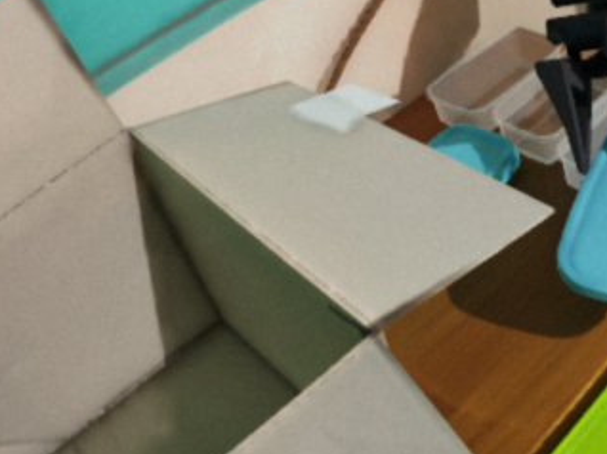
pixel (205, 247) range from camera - 0.472 metres
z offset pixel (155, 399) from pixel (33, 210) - 0.085 metres
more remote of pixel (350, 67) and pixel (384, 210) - pixel (350, 67)
